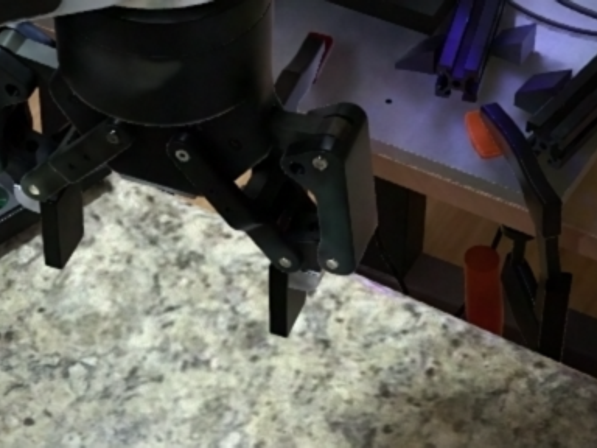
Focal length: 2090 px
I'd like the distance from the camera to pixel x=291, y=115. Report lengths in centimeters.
72.0
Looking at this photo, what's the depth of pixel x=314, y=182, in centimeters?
71.4
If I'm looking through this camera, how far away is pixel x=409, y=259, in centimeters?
211.3
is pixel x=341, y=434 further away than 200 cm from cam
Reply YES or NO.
NO
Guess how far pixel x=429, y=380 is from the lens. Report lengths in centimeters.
103.9
